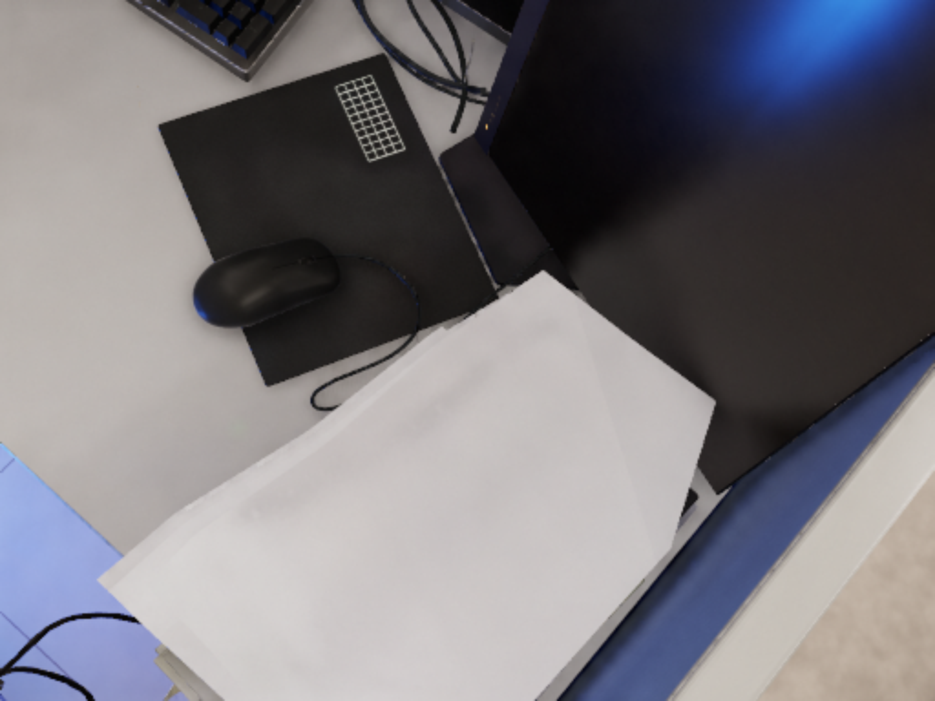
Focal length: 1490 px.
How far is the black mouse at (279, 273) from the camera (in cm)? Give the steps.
Real span ≈ 11.8 cm
Edge pixels: (195, 308), (332, 253)
Apparent span = √((332 − 195)² + (308 − 253)²) = 148 px
Depth = focal length × real span ÷ apparent span = 1490 × 11.8 ÷ 148 = 118.8 cm
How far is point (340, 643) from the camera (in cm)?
102.9
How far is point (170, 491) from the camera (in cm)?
114.9
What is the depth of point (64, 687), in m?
1.797
